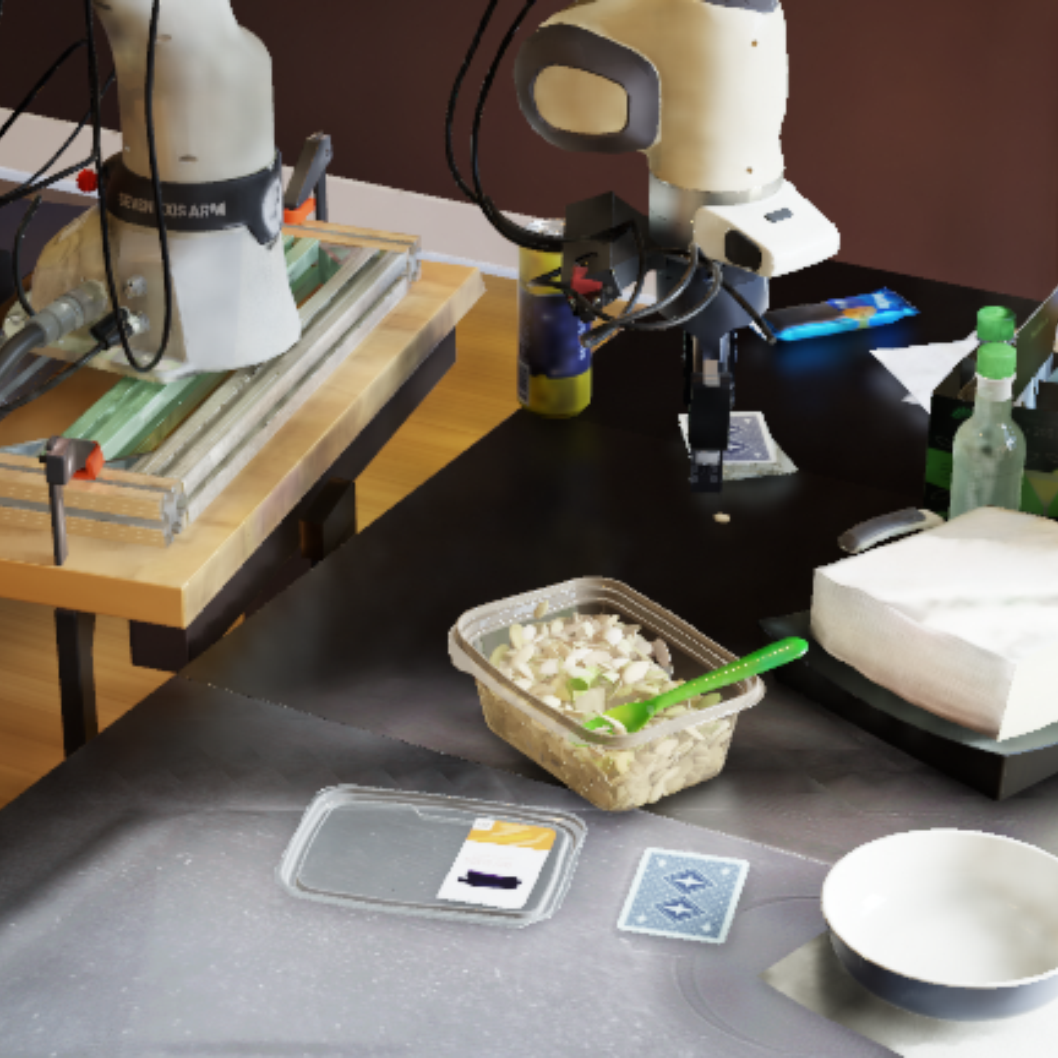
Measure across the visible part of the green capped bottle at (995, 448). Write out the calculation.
Real size ≈ 4.9 cm
Endpoints: (953, 446), (1025, 450)
Apparent size = √((1025 − 953)² + (450 − 446)²) = 72 px
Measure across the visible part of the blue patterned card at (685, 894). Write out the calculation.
Real size ≈ 6.2 cm
Endpoints: (631, 887), (736, 902)
Apparent size = √((736 − 631)² + (902 − 887)²) = 106 px
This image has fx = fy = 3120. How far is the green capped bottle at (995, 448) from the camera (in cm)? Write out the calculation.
Distance = focal length × real size / apparent size = 3120 × 4.9 / 72 = 212.3 cm
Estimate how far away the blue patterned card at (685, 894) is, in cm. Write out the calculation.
Distance = focal length × real size / apparent size = 3120 × 6.2 / 106 = 182.5 cm
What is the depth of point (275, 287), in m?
2.288
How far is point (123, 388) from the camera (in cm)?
226.5
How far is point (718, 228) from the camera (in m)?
2.023
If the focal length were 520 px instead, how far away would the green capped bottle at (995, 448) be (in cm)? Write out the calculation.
Distance = focal length × real size / apparent size = 520 × 4.9 / 72 = 35.4 cm
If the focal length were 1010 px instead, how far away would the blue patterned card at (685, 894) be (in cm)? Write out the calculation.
Distance = focal length × real size / apparent size = 1010 × 6.2 / 106 = 59.1 cm
